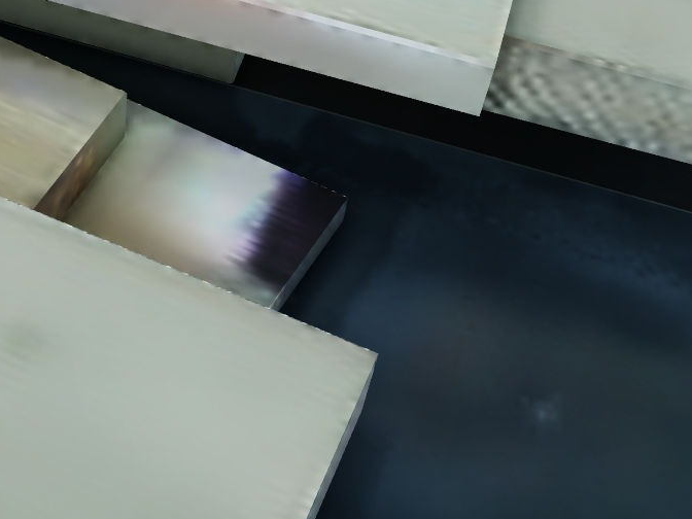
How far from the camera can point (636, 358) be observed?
0.280m

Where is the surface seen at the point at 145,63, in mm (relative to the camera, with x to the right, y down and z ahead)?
(-41, -40, 309)

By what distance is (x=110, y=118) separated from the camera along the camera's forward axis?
0.273 m

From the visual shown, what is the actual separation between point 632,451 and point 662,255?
0.047 m

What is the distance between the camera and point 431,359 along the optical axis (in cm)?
27.3

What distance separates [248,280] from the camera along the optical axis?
0.268 metres

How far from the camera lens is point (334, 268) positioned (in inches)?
11.14

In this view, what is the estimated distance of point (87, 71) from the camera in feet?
1.000

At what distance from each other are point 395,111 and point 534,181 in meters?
0.032

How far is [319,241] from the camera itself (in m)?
0.279

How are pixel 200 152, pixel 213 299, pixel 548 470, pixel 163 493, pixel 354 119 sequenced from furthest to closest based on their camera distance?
pixel 354 119 > pixel 200 152 > pixel 548 470 > pixel 213 299 > pixel 163 493

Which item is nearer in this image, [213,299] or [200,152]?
[213,299]

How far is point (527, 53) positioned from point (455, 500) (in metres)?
0.078

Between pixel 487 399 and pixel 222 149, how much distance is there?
0.226 feet

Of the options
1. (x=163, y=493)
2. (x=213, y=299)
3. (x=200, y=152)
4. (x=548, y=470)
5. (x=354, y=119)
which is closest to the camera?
(x=163, y=493)

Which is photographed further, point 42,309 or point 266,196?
point 266,196

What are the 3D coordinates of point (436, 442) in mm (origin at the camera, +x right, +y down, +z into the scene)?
(16, 32, 262)

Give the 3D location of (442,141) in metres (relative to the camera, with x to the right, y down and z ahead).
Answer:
(0.020, -0.024, 0.308)

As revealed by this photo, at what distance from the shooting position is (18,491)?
0.647 ft

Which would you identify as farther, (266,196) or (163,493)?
(266,196)

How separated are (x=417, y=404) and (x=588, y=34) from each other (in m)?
0.072

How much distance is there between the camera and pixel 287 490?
20.3 cm

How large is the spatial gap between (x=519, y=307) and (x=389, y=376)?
0.102 feet
